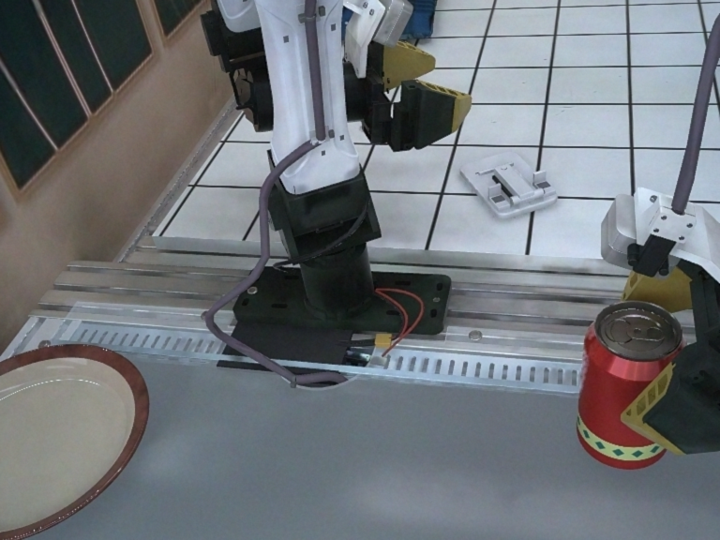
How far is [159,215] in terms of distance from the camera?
3.245 feet

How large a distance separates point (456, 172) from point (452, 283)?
188 millimetres

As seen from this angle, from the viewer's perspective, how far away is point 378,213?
846 mm

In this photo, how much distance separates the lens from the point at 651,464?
0.554 meters

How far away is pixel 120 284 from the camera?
0.811 m

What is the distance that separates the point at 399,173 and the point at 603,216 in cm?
23.4

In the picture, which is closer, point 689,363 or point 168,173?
point 689,363

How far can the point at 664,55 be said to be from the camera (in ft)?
3.393

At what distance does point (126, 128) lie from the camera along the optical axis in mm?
947

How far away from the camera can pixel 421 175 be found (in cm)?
89.1

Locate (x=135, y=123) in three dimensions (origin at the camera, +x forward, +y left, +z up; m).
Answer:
(0.966, 0.277, 0.181)

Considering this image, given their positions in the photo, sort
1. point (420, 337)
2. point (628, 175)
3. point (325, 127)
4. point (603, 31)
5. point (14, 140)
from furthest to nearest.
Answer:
point (603, 31) > point (628, 175) > point (14, 140) > point (420, 337) > point (325, 127)

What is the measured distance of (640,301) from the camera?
1.736 ft

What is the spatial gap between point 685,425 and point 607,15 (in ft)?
2.834

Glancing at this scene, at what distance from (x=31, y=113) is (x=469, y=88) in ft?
1.779

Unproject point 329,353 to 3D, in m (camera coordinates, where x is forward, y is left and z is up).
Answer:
(0.689, 0.027, -0.074)

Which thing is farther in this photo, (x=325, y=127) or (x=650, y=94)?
(x=650, y=94)

